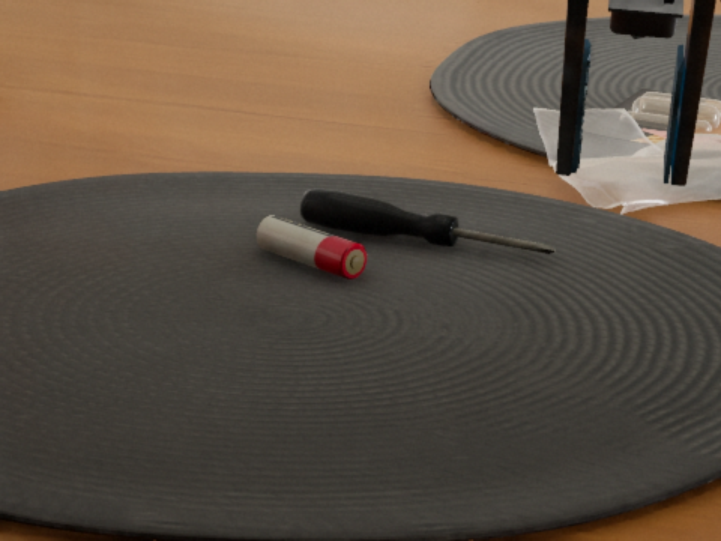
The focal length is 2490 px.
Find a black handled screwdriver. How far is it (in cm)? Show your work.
Location: (385, 215)
Opposite edges: (300, 202), (551, 253)
Span in pixels = sqrt((551 - 300)**2 + (253 - 202)**2) = 256 px
True span ~ 10.5 cm
Depth = focal length * true span / span in pixels = 2490 * 10.5 / 256 = 102.1 cm
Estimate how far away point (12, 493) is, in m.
0.733
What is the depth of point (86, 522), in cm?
71.3
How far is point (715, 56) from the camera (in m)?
1.340
